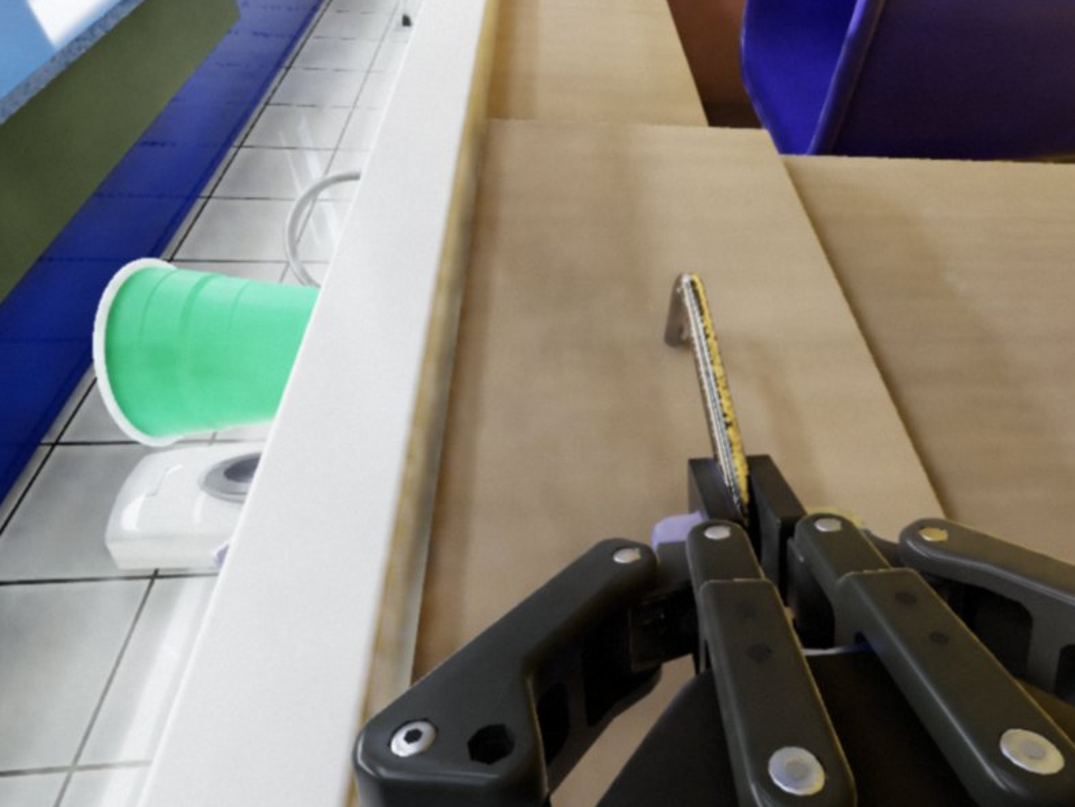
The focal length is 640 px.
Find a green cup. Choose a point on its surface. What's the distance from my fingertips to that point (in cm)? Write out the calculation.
Where the fingertips would meet: at (728, 492), depth ≈ 16.9 cm
Green cup: at (176, 327), depth ≈ 28.5 cm
Forward = object depth − fingertip depth = 28.5 − 16.9 = 11.6 cm
Right of the fingertips ≈ -22.9 cm
Down from the fingertips ≈ -5.4 cm
Total distance = √(forward² + right² + down²) = √(11.6² + (-22.9)² + (-5.4)²) = 26.2 cm
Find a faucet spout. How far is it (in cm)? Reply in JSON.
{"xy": [318, 189], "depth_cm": 99.0}
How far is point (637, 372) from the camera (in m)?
0.224
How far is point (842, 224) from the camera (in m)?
0.323
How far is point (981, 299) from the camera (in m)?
0.292
